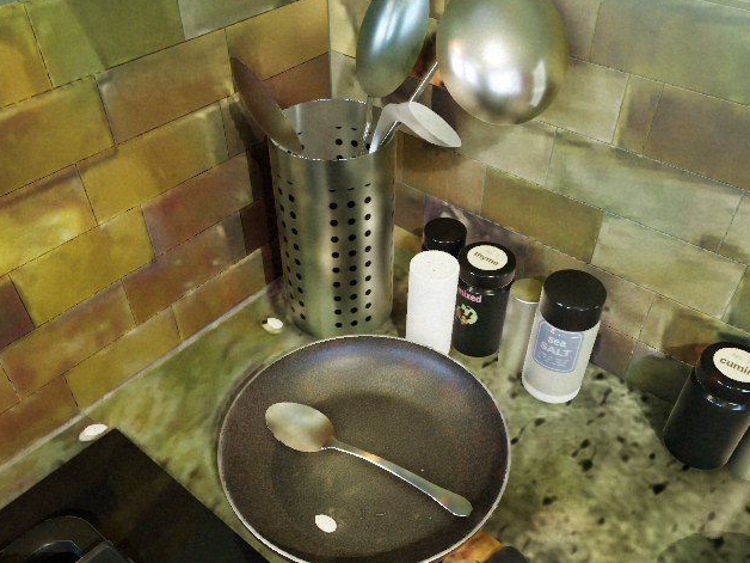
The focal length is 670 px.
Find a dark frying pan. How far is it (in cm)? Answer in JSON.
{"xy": [352, 383], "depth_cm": 54.3}
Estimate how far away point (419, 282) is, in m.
0.515
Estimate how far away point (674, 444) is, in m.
0.496
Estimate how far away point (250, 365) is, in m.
0.570
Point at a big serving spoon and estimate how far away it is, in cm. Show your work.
Location: (395, 49)
Edge pixels: (355, 54), (409, 71)
Size in the image = sqrt((409 - 355)^2 + (71 - 54)^2) = 57 px
Physical size: about 4.3 cm
Depth = focal length * physical size / size in the image = 670 * 4.3 / 57 = 50.5 cm
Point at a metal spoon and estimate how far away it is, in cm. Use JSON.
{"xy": [308, 430], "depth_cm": 51.0}
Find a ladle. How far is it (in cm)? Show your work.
Location: (498, 49)
Edge pixels: (437, 29), (564, 79)
Size in the image = sqrt((564 - 437)^2 + (79 - 29)^2) = 136 px
Physical size: about 8.5 cm
Depth = focal length * physical size / size in the image = 670 * 8.5 / 136 = 41.9 cm
